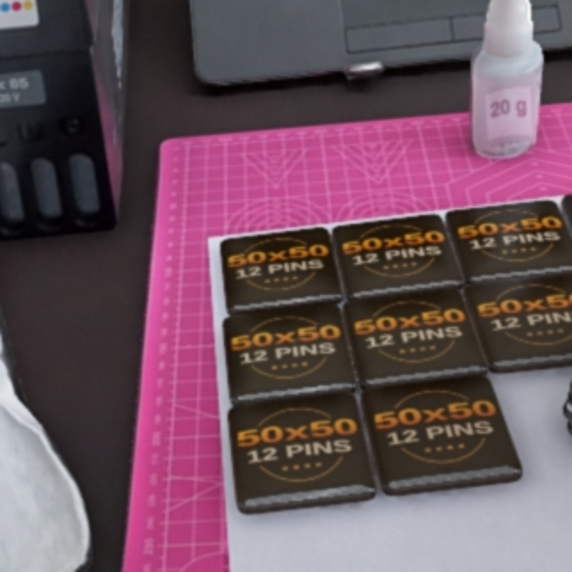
The estimated depth of the pink cutting mat at pixel 571,144 from the camera is 580mm.
Looking at the printed badge at pixel 429,258 and the tile at pixel 421,427, the camera sits closer to the tile.
When the point at 233,517 and the point at 79,224 are compared by distance to the camera, the closer is the point at 233,517.
The Euclidean distance from the printed badge at pixel 429,258 to the tile at pixel 421,427 measures 97mm.
Measured from the camera, the farther of the point at 473,180 and the point at 153,444 is the point at 473,180.
The camera sees the point at 158,325 at a depth of 502mm.
